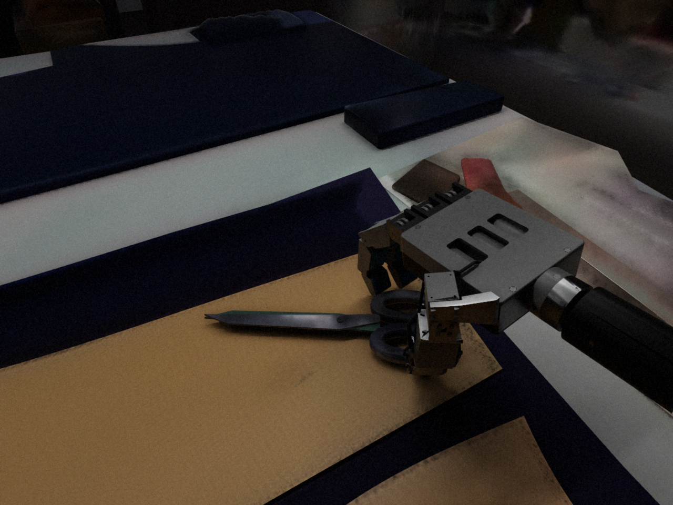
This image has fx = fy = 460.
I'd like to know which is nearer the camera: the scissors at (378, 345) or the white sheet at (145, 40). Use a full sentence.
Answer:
Looking at the scissors at (378, 345) and the white sheet at (145, 40), the camera sits closer to the scissors.
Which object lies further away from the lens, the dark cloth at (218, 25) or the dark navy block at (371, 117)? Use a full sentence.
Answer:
Of the dark cloth at (218, 25) and the dark navy block at (371, 117), the one sitting further away is the dark cloth.
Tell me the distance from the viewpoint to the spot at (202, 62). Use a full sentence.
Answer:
In camera coordinates, the spot at (202, 62) has a depth of 1.184 meters.
